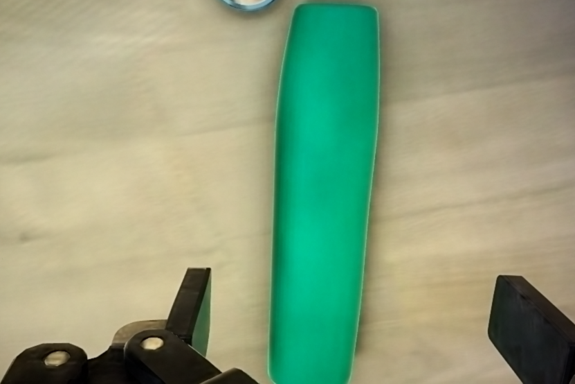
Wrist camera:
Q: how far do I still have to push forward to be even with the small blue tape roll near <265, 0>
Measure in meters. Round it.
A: About 0.09 meters.
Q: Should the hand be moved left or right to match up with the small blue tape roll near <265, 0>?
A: Left.
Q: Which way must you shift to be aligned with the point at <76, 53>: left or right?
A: Left.
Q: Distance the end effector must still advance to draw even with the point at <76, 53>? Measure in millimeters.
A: About 99 millimeters.
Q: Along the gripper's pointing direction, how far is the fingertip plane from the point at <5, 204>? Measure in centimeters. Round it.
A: About 10 centimeters.
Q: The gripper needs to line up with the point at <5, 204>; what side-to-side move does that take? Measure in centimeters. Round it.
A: Left 16 centimeters.
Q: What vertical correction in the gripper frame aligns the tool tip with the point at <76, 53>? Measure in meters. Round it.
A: Up 0.07 meters.
